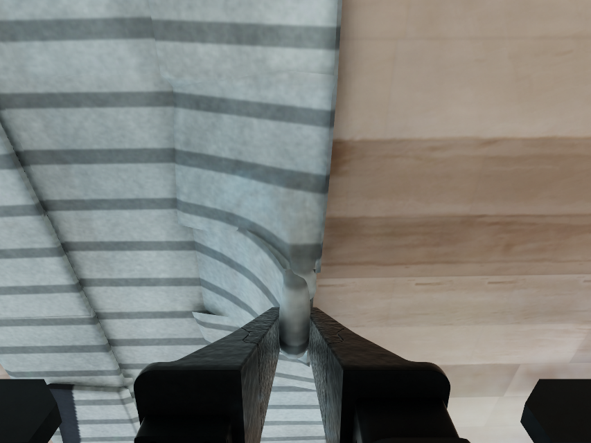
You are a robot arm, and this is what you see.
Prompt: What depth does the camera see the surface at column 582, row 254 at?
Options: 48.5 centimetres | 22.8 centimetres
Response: 22.8 centimetres

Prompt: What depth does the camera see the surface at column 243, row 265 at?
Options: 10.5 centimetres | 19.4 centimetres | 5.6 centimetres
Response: 19.4 centimetres

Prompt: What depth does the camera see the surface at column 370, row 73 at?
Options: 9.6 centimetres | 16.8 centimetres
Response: 16.8 centimetres

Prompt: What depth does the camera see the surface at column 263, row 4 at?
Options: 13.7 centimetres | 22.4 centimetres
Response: 13.7 centimetres

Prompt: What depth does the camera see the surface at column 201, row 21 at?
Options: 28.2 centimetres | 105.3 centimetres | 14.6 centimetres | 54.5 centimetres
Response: 14.6 centimetres

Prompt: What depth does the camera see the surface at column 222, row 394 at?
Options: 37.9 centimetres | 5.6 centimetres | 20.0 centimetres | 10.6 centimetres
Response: 10.6 centimetres

